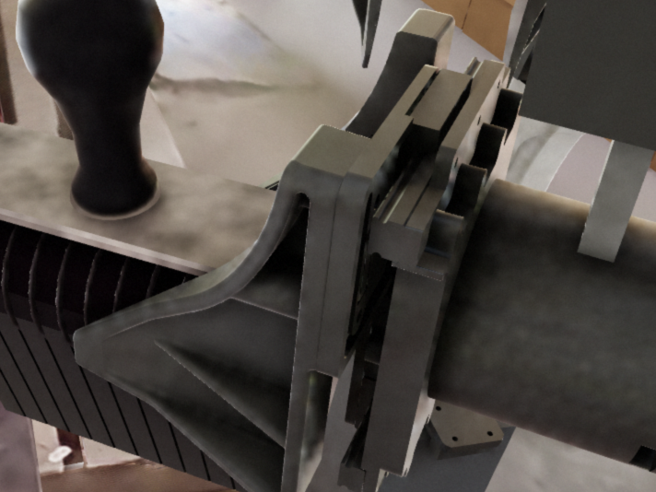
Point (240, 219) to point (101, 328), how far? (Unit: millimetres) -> Roughly 48 mm.
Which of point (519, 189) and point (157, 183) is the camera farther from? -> My answer is point (157, 183).
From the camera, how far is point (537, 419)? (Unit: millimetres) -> Somewhere near 209 mm.
